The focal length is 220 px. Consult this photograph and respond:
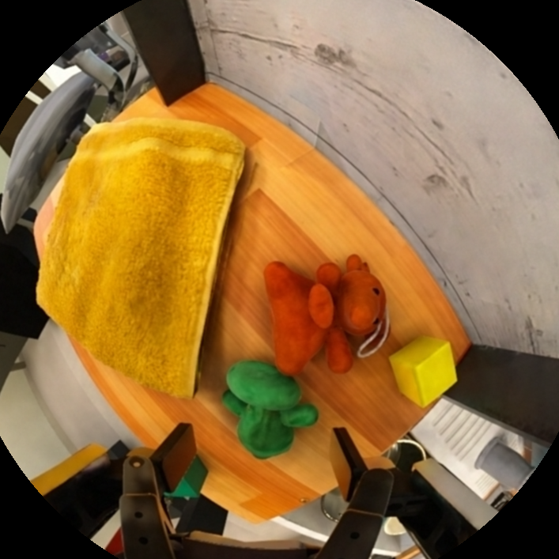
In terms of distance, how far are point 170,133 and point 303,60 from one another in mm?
90

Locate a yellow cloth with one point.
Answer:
(169, 194)

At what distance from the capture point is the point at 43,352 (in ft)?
2.180

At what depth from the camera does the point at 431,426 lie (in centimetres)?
11.7

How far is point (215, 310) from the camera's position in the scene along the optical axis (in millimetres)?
124

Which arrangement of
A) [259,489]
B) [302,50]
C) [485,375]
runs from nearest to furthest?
1. [302,50]
2. [485,375]
3. [259,489]

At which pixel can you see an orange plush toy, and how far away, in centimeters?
[341, 298], 9.8 centimeters

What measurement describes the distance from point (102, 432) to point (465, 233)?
137.4 centimetres

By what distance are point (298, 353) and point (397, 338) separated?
73 mm

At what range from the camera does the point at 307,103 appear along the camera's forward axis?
10.0 centimetres

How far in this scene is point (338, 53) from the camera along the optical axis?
57mm

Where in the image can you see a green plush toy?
(267,390)

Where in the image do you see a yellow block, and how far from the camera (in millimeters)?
[430, 376], 91 millimeters

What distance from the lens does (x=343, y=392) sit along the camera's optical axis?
0.392 ft

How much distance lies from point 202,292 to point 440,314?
0.157 metres

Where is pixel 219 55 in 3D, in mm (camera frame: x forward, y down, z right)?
(102, -176, -46)

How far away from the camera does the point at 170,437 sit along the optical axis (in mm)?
72

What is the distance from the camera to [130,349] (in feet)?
0.325

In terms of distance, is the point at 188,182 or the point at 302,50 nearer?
the point at 302,50

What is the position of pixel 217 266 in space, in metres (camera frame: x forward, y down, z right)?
(0.122, -0.008, -0.035)
